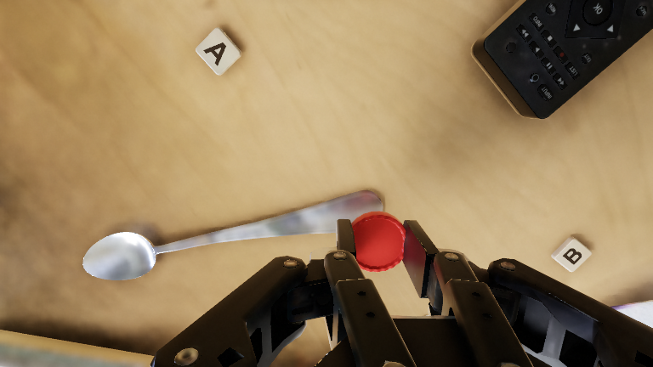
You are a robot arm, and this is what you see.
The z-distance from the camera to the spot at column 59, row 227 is 21.4 cm.
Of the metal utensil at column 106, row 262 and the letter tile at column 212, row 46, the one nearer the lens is the letter tile.
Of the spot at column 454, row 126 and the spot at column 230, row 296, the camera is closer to the spot at column 230, row 296.
